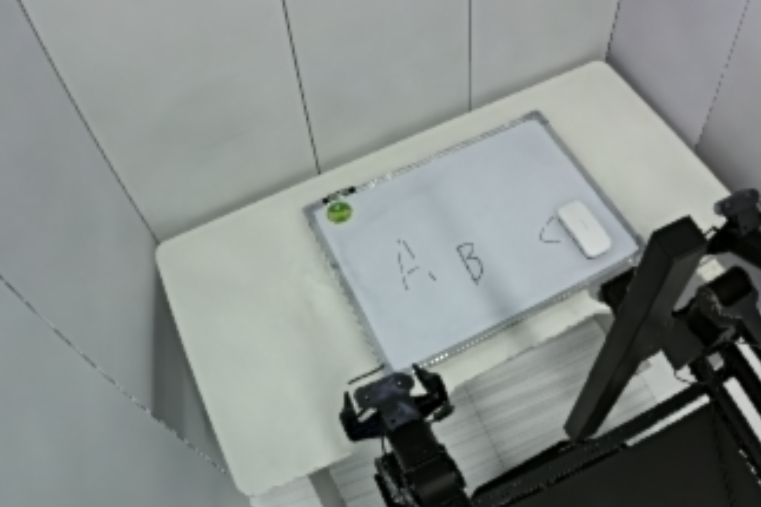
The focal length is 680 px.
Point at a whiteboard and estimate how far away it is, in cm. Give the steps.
Location: (392, 253)
Edges: (346, 297), (591, 176)
Apparent size = √((591 - 346)² + (297 - 176)²) = 273 px
True size ≈ 58.5 cm
Depth = focal length × true size / apparent size = 680 × 58.5 / 273 = 145.7 cm
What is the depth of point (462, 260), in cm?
134.3
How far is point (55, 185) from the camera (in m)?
0.952
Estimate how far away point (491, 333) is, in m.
1.239
